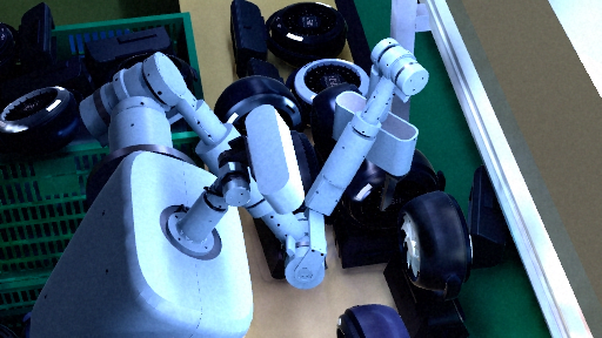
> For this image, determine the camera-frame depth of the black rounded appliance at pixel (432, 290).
2.12 m
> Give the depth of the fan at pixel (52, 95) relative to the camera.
2.54 m
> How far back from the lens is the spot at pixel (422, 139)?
2.64 m
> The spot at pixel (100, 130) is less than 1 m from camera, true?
No
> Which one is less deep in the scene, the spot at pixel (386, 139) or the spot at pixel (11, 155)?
The spot at pixel (386, 139)
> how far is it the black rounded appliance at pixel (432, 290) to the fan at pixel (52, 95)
0.97 m
